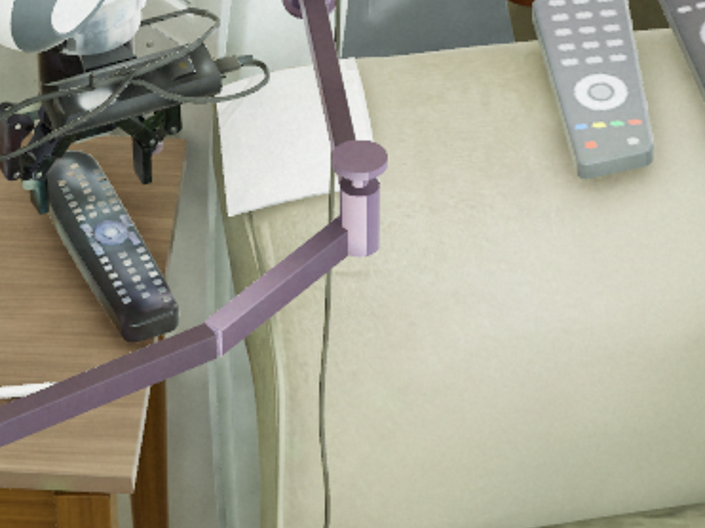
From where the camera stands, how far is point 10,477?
4.339m

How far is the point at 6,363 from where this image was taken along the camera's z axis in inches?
174.14

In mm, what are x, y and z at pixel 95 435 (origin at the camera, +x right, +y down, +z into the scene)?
(-194, 130, 4362)

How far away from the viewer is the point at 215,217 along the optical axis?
15.323 ft

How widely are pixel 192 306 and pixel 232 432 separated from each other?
0.445 feet

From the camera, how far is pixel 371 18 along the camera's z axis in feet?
15.325

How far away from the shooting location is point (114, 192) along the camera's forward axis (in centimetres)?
453.6

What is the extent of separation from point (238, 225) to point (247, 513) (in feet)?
1.675

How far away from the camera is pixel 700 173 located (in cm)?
441.5

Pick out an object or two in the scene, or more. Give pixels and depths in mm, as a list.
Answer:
- large black remote control (124, 253): 4477 mm

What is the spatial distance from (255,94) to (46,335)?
0.247m

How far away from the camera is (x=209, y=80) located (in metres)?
4.330

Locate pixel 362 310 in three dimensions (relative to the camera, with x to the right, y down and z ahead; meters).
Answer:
(0.007, 0.035, 4.391)

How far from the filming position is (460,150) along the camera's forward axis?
14.478 feet

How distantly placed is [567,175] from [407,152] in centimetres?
12.3
